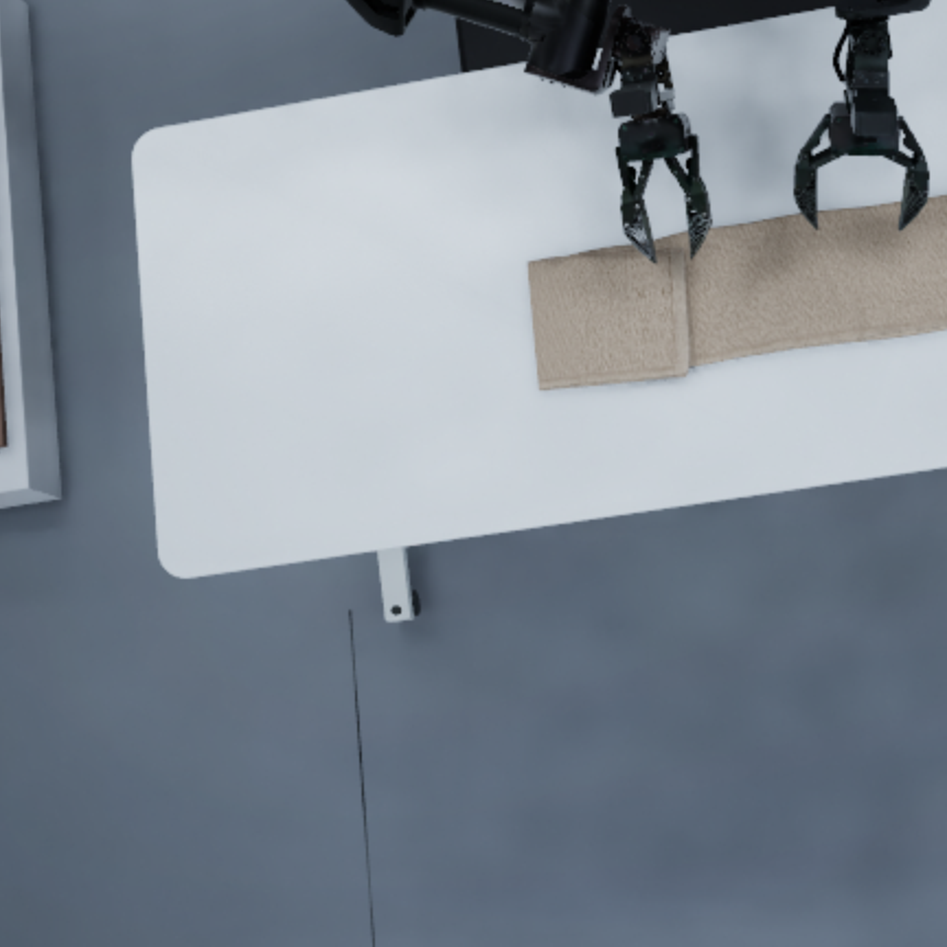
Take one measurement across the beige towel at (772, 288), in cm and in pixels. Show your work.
Actual size ≈ 16.5 cm
Endpoints: (761, 219), (782, 350)
Apparent size = √((782 − 761)² + (350 − 219)²) = 133 px
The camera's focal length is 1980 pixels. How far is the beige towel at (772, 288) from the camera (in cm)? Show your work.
Depth = focal length × actual size ÷ apparent size = 1980 × 16.5 ÷ 133 = 245.6 cm
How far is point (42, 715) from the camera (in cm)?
327.7
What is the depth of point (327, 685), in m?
3.209
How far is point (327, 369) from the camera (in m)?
2.472
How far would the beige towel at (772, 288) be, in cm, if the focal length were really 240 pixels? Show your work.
Depth = focal length × actual size ÷ apparent size = 240 × 16.5 ÷ 133 = 29.8 cm
